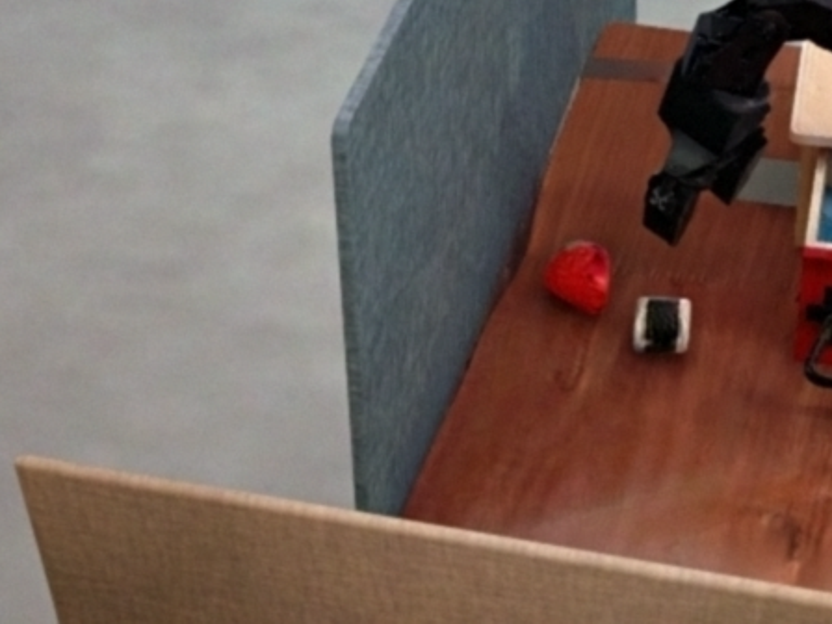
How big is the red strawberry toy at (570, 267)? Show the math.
Actual size ≈ 4.1 cm
Opposite edges: (551, 258), (607, 285)
Apparent size = √((607 − 551)² + (285 − 258)²) = 62 px
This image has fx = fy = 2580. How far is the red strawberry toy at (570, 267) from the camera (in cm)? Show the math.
Depth = focal length × actual size ÷ apparent size = 2580 × 4.1 ÷ 62 = 170.6 cm
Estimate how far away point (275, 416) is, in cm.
262.7
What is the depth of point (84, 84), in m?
3.080
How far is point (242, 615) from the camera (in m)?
1.425
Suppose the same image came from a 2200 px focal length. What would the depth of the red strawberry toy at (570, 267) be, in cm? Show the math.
Depth = focal length × actual size ÷ apparent size = 2200 × 4.1 ÷ 62 = 145.5 cm
